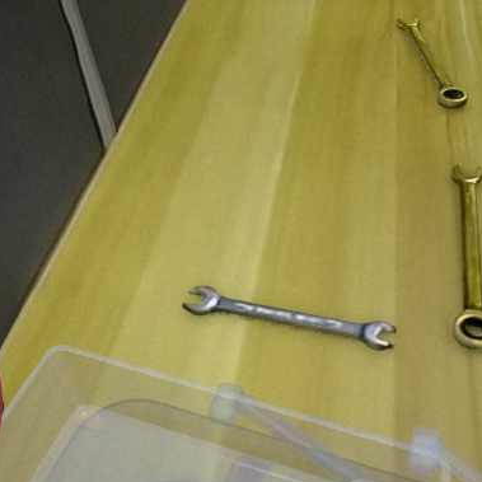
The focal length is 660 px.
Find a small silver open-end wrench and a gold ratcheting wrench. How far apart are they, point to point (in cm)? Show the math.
Small silver open-end wrench: at (322, 322), depth ≈ 36.4 cm
Gold ratcheting wrench: at (471, 318), depth ≈ 35.7 cm
Offset in the image plane ≈ 8.0 cm
Depth offset = 36.4 − 35.7 = 0.7 cm
Total distance = √(offset in the image plane² + depth offset²) = √(8.0² + 0.7²) = 8.0 cm
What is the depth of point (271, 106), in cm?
53.9
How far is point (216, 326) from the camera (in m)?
0.373
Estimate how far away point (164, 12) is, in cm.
65.2
